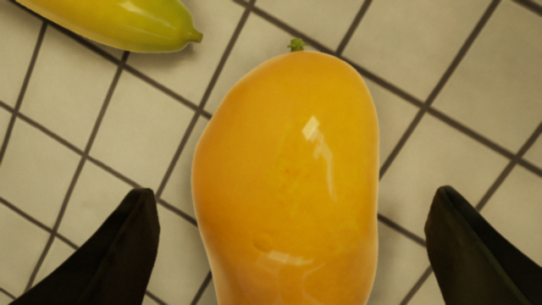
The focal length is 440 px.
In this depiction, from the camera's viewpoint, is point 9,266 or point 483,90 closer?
point 483,90

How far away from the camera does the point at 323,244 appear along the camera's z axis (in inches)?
5.14

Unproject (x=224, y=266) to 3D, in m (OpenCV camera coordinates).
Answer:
(-0.015, 0.037, 0.143)

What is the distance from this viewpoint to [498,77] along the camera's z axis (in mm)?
160

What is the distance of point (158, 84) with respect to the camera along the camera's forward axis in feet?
0.619

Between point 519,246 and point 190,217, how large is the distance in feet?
0.454

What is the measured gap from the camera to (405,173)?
17.5 centimetres

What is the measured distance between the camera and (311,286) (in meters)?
0.138

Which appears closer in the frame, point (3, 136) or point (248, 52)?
point (248, 52)

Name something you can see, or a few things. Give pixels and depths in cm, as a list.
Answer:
- yellow orange mango (268, 201): 12.7 cm

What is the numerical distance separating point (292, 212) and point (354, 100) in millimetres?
38

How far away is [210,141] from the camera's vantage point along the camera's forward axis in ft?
0.455

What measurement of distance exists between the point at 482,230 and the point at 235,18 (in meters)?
0.117

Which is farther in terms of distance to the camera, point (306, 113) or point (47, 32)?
point (47, 32)

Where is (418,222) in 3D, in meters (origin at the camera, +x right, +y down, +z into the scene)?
(0.061, 0.029, 0.179)

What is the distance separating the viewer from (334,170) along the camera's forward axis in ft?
0.417

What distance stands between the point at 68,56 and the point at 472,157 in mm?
175

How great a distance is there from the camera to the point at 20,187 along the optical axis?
21.7cm
